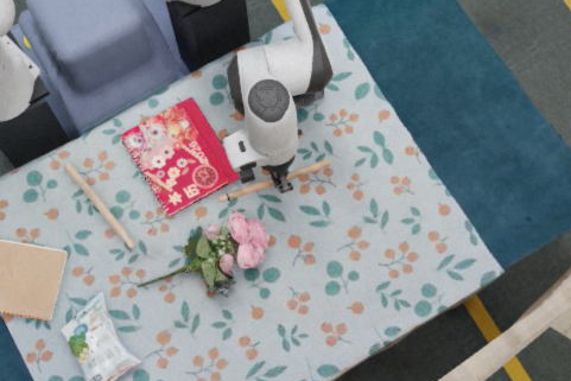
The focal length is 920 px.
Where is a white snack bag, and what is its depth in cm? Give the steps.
Pixel: (96, 362)
Endpoints: (78, 311), (117, 377)
Size in pixels = sqrt((117 - 78)^2 + (377 - 311)^2) = 77 px
Physical size ≈ 15.6 cm
Depth = focal length * physical size / size in pixels = 920 * 15.6 / 77 = 186.4 cm
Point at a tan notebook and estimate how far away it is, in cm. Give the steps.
Pixel: (19, 268)
Endpoints: (1, 313), (13, 242)
Size in pixels = sqrt((13 - 1)^2 + (313 - 242)^2) = 72 px
Physical size ≈ 14.7 cm
Depth = focal length * physical size / size in pixels = 920 * 14.7 / 72 = 187.8 cm
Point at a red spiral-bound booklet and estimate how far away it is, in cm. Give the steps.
Pixel: (201, 160)
Endpoints: (143, 177), (217, 135)
Size in pixels = sqrt((217 - 143)^2 + (177 - 135)^2) = 85 px
Physical size ≈ 17.6 cm
Depth = focal length * physical size / size in pixels = 920 * 17.6 / 85 = 190.5 cm
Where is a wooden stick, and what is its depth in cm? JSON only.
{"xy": [110, 221], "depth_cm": 187.0}
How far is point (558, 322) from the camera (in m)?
2.506
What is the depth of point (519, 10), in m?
2.874
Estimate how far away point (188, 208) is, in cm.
189.5
